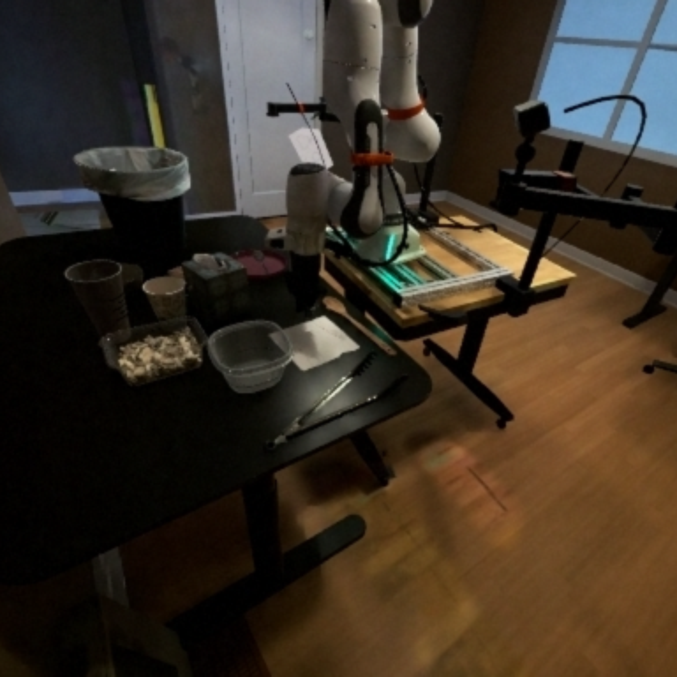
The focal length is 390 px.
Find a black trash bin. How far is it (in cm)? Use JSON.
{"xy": [145, 231], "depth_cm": 116.4}
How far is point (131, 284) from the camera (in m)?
1.012
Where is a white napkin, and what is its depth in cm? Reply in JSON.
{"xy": [323, 332], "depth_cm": 101.9}
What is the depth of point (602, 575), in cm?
132.5
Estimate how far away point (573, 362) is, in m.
2.306
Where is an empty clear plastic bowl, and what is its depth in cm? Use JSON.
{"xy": [231, 346], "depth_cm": 86.5}
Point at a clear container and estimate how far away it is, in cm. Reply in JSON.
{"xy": [117, 341], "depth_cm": 83.1}
